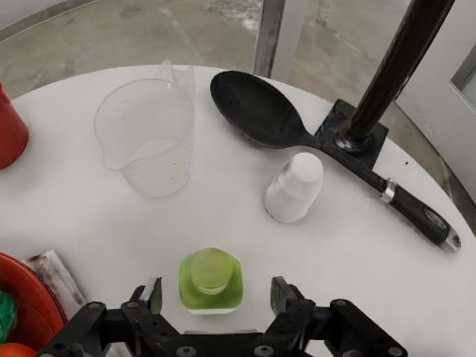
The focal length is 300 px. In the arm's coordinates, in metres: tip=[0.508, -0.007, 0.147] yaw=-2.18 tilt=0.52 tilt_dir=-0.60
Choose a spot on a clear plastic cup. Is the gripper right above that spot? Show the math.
Clear plastic cup: at (150, 151)
Going straight down, the gripper lands at: (213, 293)
Offset right in the picture ≈ -0.066 m
Offset up in the picture ≈ 0.143 m
Picture right, in the arm's axes = (cos(yaw), sin(yaw)) = (cos(-2.18), sin(-2.18)) = (-0.572, -0.820)
Picture up, in the arm's axes = (-sin(yaw), cos(yaw)) = (0.820, -0.572)
Move = offset right * picture right + offset up * picture up = -0.066 * (-0.572, -0.820) + 0.143 * (0.820, -0.572) = (0.155, -0.028) m
Goal = tip + move = (0.508, -0.007) + (0.155, -0.028) = (0.663, -0.035) m
Length of the move = sqrt(0.155^2 + (-0.028)^2) = 0.158 m
Lined up (within 0.02 m)? 0.158 >= 0.02, so no
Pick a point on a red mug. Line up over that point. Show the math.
Red mug: at (8, 137)
Going straight down, the gripper lands at: (213, 293)
Offset right in the picture ≈ -0.228 m
Offset up in the picture ≈ 0.143 m
Picture right, in the arm's axes = (cos(yaw), sin(yaw)) = (cos(-2.18), sin(-2.18)) = (-0.572, -0.820)
Picture up, in the arm's axes = (-sin(yaw), cos(yaw)) = (0.820, -0.572)
Move = offset right * picture right + offset up * picture up = -0.228 * (-0.572, -0.820) + 0.143 * (0.820, -0.572) = (0.248, 0.105) m
Goal = tip + move = (0.508, -0.007) + (0.248, 0.105) = (0.756, 0.098) m
Length of the move = sqrt(0.248^2 + 0.105^2) = 0.269 m
Lined up before the move (within 0.02 m)? 0.269 >= 0.02, so no
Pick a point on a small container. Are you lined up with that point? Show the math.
Small container: at (303, 170)
Going straight down, the gripper lands at: (213, 293)
Offset right in the picture ≈ 0.067 m
Offset up in the picture ≈ 0.082 m
Picture right, in the arm's axes = (cos(yaw), sin(yaw)) = (cos(-2.18), sin(-2.18)) = (-0.572, -0.820)
Picture up, in the arm's axes = (-sin(yaw), cos(yaw)) = (0.820, -0.572)
Move = offset right * picture right + offset up * picture up = 0.067 * (-0.572, -0.820) + 0.082 * (0.820, -0.572) = (0.029, -0.102) m
Goal = tip + move = (0.508, -0.007) + (0.029, -0.102) = (0.537, -0.109) m
Length of the move = sqrt(0.029^2 + (-0.102)^2) = 0.106 m
Lined up (within 0.02 m)? 0.106 >= 0.02, so no
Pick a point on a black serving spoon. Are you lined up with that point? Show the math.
Black serving spoon: at (251, 118)
Going straight down, the gripper lands at: (213, 293)
Offset right in the picture ≈ 0.044 m
Offset up in the picture ≈ 0.184 m
Picture right, in the arm's axes = (cos(yaw), sin(yaw)) = (cos(-2.18), sin(-2.18)) = (-0.572, -0.820)
Picture up, in the arm's axes = (-sin(yaw), cos(yaw)) = (0.820, -0.572)
Move = offset right * picture right + offset up * picture up = 0.044 * (-0.572, -0.820) + 0.184 * (0.820, -0.572) = (0.126, -0.141) m
Goal = tip + move = (0.508, -0.007) + (0.126, -0.141) = (0.634, -0.148) m
Length of the move = sqrt(0.126^2 + (-0.141)^2) = 0.189 m
Lined up (within 0.02 m)? 0.189 >= 0.02, so no
